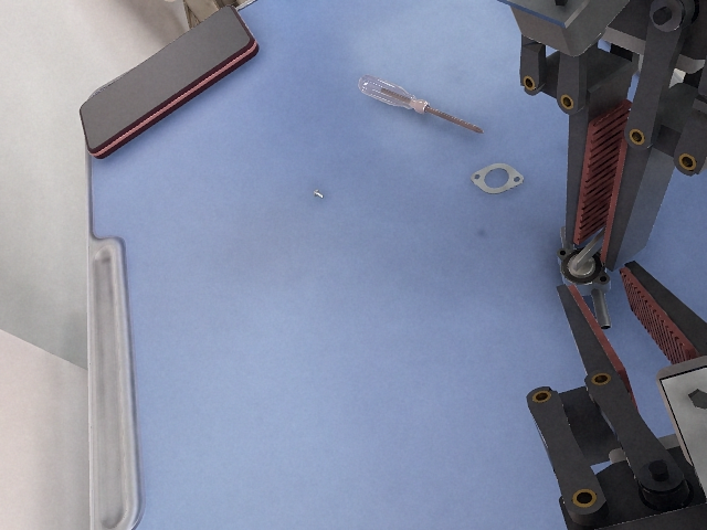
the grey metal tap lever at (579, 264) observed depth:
28 centimetres
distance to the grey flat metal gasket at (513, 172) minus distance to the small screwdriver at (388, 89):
-5 centimetres
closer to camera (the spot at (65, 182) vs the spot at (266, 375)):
the spot at (266, 375)
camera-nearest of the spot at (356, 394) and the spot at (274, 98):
the spot at (356, 394)
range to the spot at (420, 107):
38 centimetres
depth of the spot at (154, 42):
133 centimetres
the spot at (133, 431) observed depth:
35 centimetres
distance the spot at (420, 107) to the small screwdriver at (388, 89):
3 centimetres
